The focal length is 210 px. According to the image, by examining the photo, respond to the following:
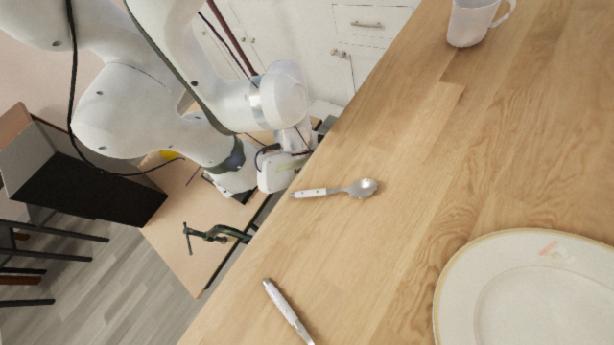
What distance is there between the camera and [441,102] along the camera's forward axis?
0.423 m

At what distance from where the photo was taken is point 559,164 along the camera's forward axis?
31.7 centimetres

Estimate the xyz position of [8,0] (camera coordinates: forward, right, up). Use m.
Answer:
(0.209, -0.291, 0.168)

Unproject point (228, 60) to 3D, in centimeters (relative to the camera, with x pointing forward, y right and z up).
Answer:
(188.2, -68.5, 98.0)

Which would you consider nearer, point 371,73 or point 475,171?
point 475,171

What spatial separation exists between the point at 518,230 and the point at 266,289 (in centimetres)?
36.8

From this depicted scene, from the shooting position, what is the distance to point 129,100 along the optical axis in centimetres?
31.6

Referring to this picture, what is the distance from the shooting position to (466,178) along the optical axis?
0.346 meters

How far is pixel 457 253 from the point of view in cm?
28.6

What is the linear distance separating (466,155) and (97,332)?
7.497 ft

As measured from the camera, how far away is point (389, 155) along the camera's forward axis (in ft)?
1.327

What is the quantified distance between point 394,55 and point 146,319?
1.953 m

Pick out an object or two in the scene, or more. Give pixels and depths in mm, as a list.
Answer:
- cabinet drawer (375, 17): 833 mm
- spoon (361, 187): 390 mm
- white cup (469, 29): 430 mm

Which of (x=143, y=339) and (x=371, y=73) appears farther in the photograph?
(x=143, y=339)

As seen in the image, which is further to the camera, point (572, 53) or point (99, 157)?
point (99, 157)

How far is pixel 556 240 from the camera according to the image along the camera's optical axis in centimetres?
26.3

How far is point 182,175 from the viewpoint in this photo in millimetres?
758

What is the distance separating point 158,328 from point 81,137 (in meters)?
1.562
